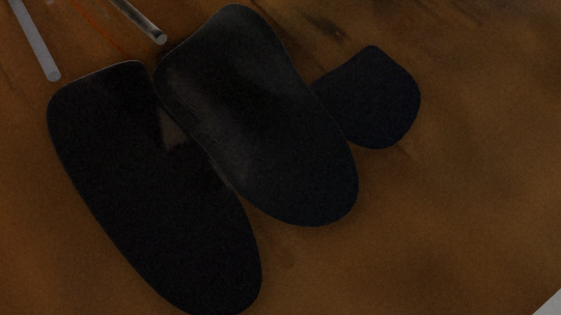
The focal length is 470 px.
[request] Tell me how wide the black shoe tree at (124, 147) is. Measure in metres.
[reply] 0.078 m
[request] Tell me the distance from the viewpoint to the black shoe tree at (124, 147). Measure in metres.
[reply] 0.299 m
